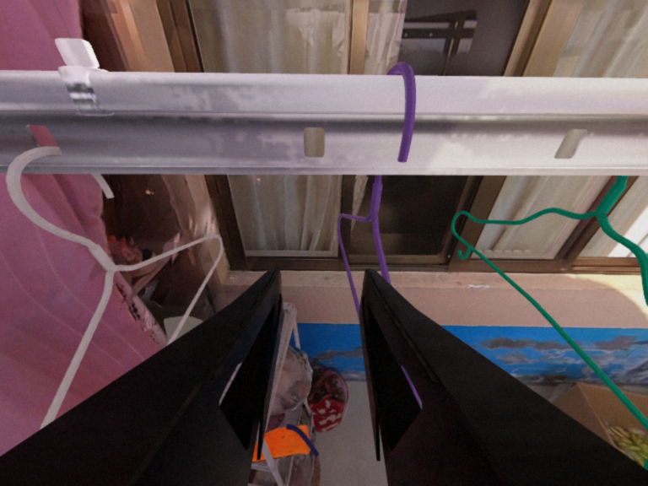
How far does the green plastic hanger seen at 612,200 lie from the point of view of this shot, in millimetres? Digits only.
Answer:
195
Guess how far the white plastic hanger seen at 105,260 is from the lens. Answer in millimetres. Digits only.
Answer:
200
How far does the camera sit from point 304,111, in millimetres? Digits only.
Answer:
143
